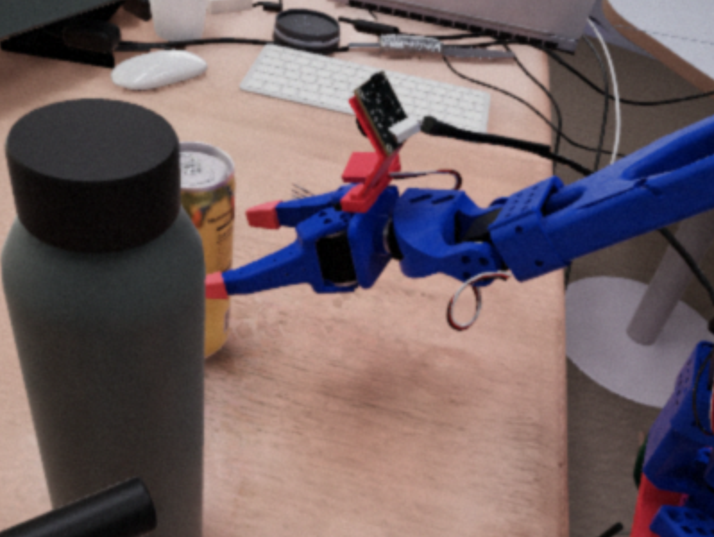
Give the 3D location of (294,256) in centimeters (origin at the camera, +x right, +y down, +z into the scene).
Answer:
(-3.5, -0.7, 42.0)

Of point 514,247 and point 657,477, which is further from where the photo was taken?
point 657,477

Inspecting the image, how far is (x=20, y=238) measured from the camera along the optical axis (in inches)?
10.16

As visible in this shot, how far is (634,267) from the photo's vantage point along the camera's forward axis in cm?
193.9

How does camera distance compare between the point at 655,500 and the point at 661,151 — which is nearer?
the point at 661,151

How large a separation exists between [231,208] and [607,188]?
21.8 cm

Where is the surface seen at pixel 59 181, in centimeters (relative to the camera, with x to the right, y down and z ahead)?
(-9.1, -2.7, 23.1)

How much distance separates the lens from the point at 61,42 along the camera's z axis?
823 mm

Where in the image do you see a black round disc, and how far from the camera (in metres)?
(297, 29), 0.915 metres

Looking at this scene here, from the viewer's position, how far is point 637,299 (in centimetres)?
181.9

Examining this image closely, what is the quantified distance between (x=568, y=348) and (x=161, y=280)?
4.924 feet

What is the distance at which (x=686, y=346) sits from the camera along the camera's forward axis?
1710 millimetres

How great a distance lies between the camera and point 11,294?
0.263 m

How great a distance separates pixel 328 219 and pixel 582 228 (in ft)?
0.463

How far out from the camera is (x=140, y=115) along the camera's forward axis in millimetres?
265

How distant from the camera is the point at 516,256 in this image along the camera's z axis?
0.379 meters

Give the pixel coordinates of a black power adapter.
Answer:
(85, 31)

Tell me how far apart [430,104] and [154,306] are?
2.082 feet
